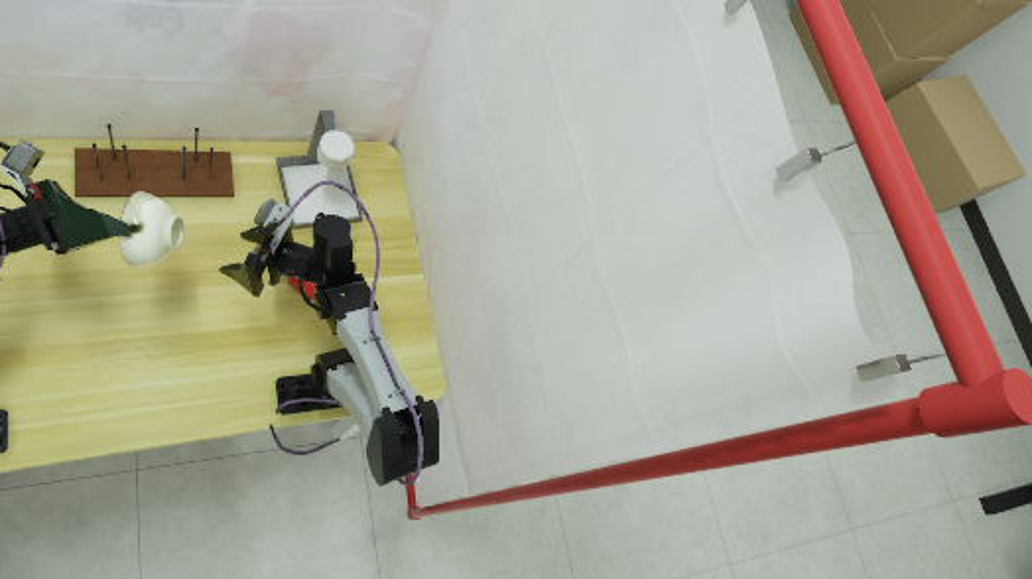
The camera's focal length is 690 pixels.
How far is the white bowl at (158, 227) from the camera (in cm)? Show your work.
Actual span ≈ 10.5 cm
Opposite edges: (150, 195), (150, 265)
Apparent span = 265 - 195 = 70 px
Distance from the camera = focal length × actual span / apparent span = 690 × 10.5 / 70 = 103.5 cm
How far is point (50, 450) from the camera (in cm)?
111.8
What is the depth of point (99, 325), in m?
1.211
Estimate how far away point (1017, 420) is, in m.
0.393
